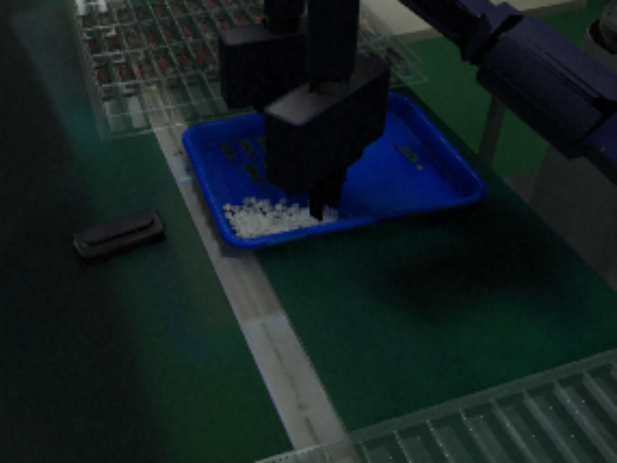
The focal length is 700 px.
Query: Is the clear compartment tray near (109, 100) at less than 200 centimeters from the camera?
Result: Yes.
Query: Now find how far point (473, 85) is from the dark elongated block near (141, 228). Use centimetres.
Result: 194.7
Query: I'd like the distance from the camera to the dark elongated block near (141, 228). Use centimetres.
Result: 81.1
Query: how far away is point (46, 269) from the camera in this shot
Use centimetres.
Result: 78.7
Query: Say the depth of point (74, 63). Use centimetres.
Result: 112.1
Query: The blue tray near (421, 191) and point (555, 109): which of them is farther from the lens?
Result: blue tray near (421, 191)
